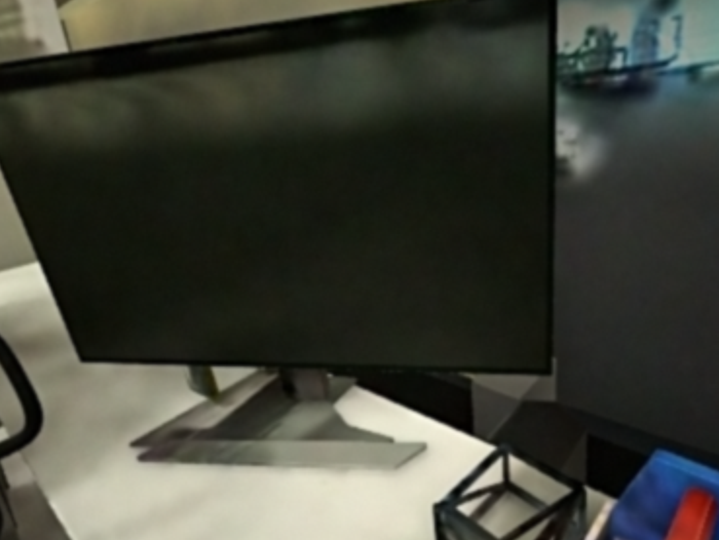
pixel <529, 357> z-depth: 19.2 inches
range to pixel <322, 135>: 17.6 inches
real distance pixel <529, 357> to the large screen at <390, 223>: 8.1 inches
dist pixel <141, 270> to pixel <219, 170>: 6.8 inches
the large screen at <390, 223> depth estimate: 18.4 inches
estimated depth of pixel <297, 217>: 19.4 inches
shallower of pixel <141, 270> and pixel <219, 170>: Pixel <219, 170>
